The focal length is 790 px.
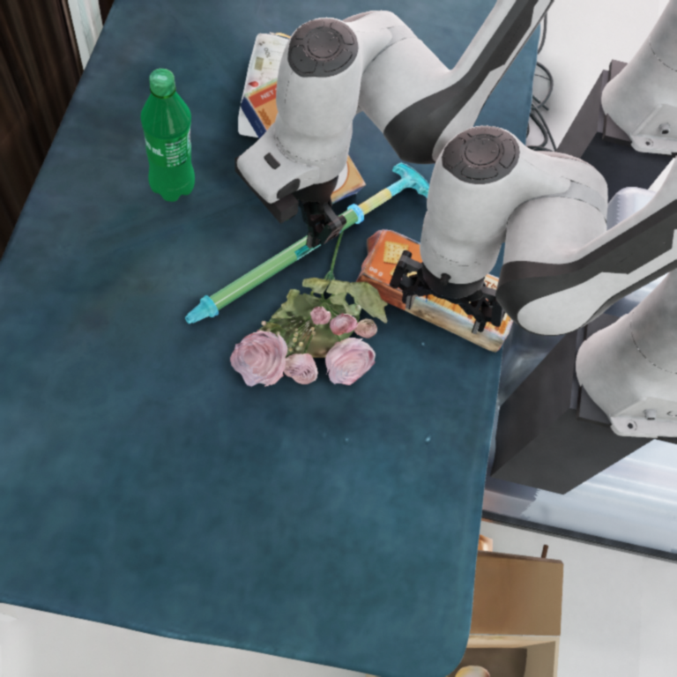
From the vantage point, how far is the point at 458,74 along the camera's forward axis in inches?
31.72

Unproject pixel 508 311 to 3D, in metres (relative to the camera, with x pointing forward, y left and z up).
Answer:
(0.764, -0.163, 0.026)

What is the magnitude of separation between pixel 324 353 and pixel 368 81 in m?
0.386

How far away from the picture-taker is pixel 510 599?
4.390 ft

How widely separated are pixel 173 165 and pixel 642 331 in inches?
25.63

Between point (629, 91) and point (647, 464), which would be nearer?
point (629, 91)

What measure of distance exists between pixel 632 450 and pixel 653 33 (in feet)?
2.072

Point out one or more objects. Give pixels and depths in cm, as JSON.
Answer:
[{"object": "pink artificial flower bouquet", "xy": [301, 334], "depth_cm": 109.4}, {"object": "green plastic bottle", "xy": [170, 144], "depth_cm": 104.4}]

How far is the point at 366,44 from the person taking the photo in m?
0.803

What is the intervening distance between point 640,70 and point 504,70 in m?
0.527

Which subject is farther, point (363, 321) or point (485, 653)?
point (485, 653)

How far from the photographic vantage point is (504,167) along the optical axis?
2.407 feet

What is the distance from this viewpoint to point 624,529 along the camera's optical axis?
1559 millimetres

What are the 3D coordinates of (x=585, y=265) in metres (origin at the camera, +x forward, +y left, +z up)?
(0.690, -0.215, 0.063)

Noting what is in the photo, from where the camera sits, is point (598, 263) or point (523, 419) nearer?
point (598, 263)

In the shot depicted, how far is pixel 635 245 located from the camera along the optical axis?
658 millimetres

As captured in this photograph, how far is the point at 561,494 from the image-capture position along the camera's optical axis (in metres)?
1.464

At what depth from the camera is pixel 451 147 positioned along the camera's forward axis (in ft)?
2.470
